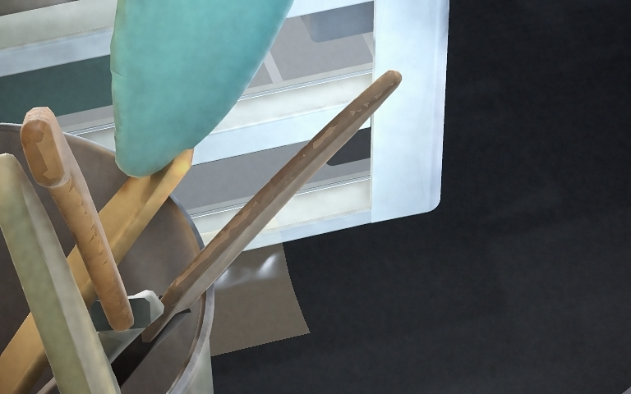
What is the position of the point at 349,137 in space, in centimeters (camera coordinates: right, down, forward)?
(0.8, -1.4, 44.7)

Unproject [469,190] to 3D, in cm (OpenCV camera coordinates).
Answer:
(5.8, -0.2, 70.2)

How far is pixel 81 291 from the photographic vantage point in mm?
487

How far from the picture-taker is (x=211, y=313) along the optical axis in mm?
454

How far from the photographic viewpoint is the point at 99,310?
0.384 meters

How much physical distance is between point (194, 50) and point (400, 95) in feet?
0.737

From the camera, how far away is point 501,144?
0.719 meters

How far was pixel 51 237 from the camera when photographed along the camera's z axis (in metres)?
0.330

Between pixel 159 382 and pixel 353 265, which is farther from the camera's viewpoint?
pixel 353 265

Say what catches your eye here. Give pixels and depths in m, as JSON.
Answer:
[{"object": "wooden spatula", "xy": [121, 322], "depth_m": 0.375}, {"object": "olive-green spatula", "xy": [19, 201], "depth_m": 0.293}]

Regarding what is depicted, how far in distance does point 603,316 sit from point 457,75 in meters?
0.136

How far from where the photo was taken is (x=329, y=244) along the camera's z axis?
2.240ft

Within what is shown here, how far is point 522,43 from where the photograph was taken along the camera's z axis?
762mm

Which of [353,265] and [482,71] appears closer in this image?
[353,265]

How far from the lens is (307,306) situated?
66.1 centimetres

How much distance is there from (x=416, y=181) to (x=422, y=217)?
0.69 inches

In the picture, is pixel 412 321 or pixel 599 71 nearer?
pixel 412 321
